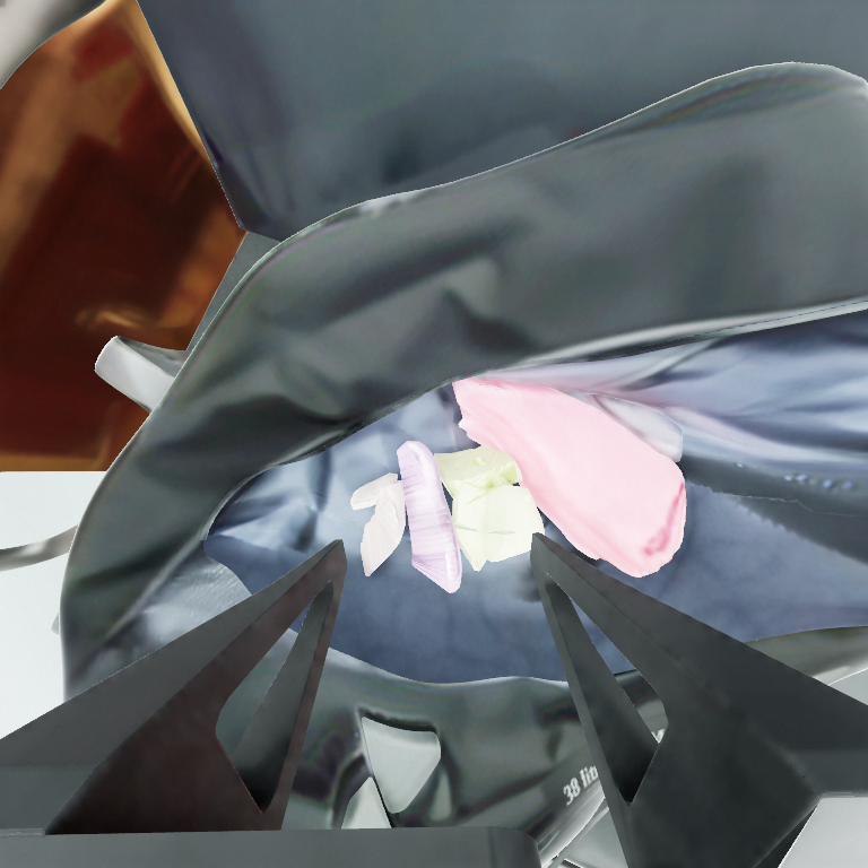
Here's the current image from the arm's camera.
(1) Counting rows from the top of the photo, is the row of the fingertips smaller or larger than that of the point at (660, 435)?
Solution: The row number is larger for the fingertips.
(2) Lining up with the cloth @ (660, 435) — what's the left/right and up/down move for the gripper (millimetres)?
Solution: The sideways and vertical offset from the gripper's axis to the cloth @ (660, 435) is 180 millimeters to the right and 4 millimeters up.
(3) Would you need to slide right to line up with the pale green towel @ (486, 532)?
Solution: Yes.
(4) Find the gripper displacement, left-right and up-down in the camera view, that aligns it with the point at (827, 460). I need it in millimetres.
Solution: For a straight-on approach to the point at (827, 460), shift the end effector 233 millimeters to the right and 10 millimeters up.
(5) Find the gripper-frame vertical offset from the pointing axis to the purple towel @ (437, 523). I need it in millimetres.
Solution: The gripper's vertical error to the purple towel @ (437, 523), expressed in its own frame, is 62 millimeters down.
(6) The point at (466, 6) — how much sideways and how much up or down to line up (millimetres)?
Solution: Before approaching the point at (466, 6), the arm must first move 17 millimeters to the right and 256 millimeters up.
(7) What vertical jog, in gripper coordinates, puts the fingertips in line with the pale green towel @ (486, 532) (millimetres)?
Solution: The gripper's vertical error to the pale green towel @ (486, 532), expressed in its own frame, is 70 millimeters down.
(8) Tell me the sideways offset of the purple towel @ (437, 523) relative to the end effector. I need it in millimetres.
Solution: The side-to-side move that centers the gripper on the purple towel @ (437, 523) is 2 millimeters to the right.
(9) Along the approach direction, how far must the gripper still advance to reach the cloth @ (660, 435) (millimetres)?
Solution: For the fingertips to be even with the cloth @ (660, 435), the arm must advance 117 millimeters.
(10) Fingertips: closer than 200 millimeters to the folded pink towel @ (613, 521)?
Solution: Yes.
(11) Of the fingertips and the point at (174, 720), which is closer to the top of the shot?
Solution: The fingertips are nearer the top of the shot than the point at (174, 720).
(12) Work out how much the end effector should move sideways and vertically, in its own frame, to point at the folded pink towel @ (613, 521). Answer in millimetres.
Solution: To center the folded pink towel @ (613, 521) on the tool axis, the gripper moves 132 millimeters to the right and 51 millimeters down.
